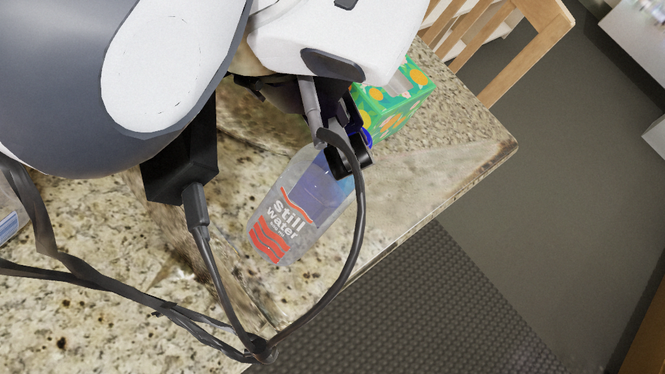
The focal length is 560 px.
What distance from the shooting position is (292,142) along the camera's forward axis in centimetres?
67.0

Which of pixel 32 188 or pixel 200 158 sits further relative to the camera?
pixel 200 158

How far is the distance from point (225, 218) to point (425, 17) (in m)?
0.836

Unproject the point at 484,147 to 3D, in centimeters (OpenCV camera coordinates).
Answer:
(23.1, -6.0, 84.9)

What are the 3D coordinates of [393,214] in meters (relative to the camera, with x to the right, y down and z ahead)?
(0.074, 0.034, 0.687)

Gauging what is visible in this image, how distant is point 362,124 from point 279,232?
0.540 ft

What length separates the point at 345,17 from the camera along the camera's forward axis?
256 millimetres

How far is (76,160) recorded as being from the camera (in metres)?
0.183

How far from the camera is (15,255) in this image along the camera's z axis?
580mm

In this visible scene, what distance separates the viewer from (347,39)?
0.253 metres

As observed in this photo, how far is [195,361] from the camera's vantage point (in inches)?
23.67

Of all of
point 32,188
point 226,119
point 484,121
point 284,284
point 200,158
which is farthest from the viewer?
point 484,121

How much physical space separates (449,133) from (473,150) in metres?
0.045

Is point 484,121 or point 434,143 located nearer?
point 434,143

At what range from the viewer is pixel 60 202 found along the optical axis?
0.632 m

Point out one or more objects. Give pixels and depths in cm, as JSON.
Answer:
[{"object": "wooden chair", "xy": [554, 25], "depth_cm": 105.8}]

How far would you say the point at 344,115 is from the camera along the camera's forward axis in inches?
13.92

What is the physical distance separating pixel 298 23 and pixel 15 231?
45.9cm
